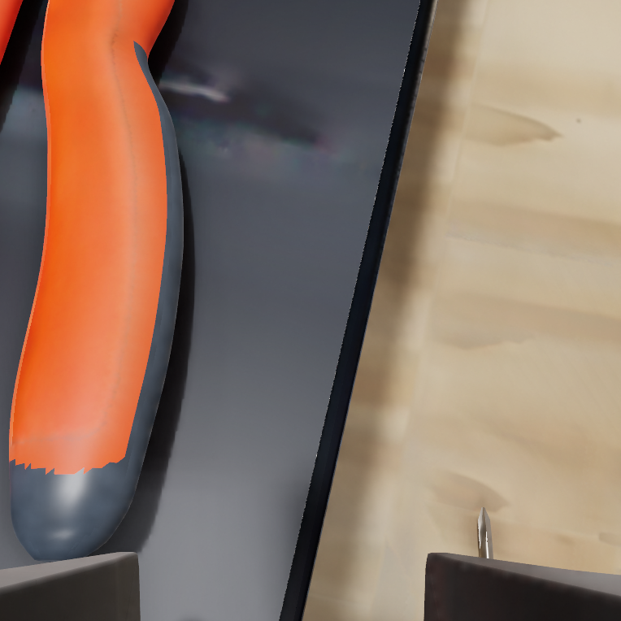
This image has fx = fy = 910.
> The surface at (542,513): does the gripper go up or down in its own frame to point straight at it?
down
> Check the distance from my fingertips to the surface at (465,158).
around 12.6 inches
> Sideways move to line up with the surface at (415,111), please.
2.6 inches to the right
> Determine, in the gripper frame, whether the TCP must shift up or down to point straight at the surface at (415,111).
up
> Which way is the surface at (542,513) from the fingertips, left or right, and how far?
4.0 inches to the right
